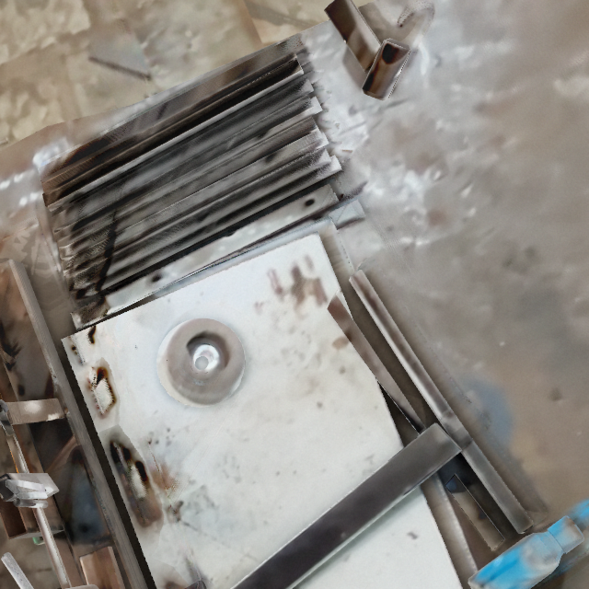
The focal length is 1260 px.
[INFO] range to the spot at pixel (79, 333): 143 cm
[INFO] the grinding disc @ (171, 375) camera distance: 140 cm
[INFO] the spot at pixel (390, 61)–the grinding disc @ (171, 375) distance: 44 cm
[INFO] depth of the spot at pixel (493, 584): 132 cm
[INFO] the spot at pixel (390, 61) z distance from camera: 145 cm
